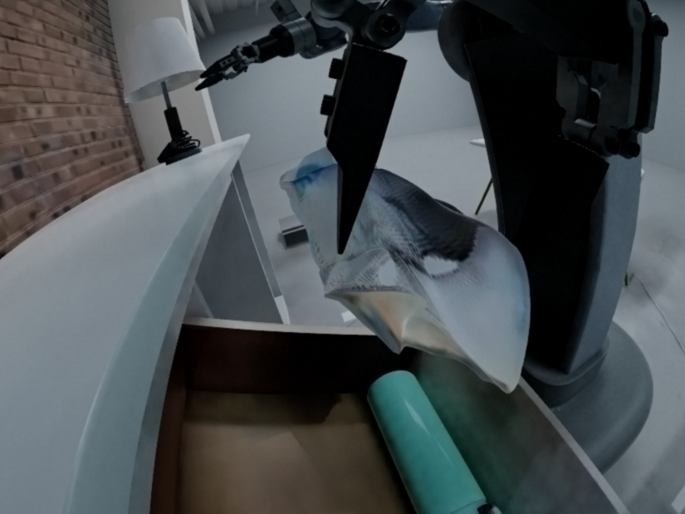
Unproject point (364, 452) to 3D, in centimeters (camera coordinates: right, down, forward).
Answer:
(2.6, 21.4, 29.1)

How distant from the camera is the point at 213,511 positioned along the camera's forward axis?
7.32 inches

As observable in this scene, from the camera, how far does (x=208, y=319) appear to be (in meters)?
0.288

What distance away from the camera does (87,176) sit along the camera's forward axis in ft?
2.788

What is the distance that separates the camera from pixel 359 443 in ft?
0.986

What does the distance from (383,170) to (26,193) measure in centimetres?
95.8

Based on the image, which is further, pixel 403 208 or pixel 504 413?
pixel 504 413

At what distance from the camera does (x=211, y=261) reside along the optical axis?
0.798m

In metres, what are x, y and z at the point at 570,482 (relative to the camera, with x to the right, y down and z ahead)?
(0.172, 0.164, 0.140)

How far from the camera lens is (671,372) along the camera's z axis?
0.546 meters

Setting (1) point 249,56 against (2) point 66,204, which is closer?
(1) point 249,56

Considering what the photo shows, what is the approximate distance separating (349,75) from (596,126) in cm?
8.4

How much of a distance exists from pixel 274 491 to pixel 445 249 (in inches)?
10.61

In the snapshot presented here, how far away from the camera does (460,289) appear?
9.7cm

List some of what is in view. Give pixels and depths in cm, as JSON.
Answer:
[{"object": "teal water bottle", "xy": [440, 461], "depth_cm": 22.9}]

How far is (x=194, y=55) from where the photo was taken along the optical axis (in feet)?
1.877

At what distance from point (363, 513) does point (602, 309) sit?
1.378ft
